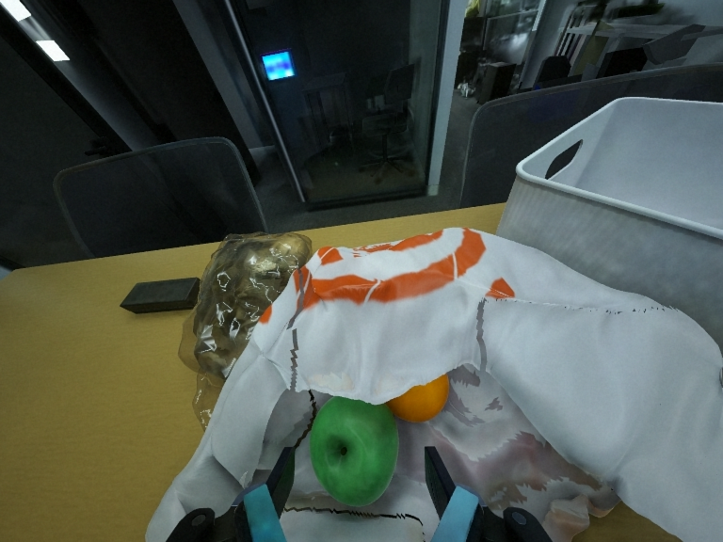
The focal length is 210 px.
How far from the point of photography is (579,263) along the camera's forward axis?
0.233 m

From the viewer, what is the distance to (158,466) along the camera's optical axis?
23.7cm

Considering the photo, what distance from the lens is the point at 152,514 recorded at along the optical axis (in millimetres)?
213

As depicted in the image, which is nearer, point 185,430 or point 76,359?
point 185,430

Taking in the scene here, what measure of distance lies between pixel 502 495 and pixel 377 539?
11.9 centimetres

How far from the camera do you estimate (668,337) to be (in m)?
0.158

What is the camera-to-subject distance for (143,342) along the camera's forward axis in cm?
34.4

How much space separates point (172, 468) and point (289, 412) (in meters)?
0.168

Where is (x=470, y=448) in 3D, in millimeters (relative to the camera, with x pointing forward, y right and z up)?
(193, 100, -163)

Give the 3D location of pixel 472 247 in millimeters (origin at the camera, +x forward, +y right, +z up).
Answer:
(218, 114, 25)

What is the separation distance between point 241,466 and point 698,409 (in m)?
0.324

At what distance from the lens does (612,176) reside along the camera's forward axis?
0.354 meters

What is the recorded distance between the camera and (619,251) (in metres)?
0.199

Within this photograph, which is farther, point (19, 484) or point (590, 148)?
point (590, 148)

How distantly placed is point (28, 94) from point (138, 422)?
5.543 feet

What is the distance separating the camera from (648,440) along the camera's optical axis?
0.144 m
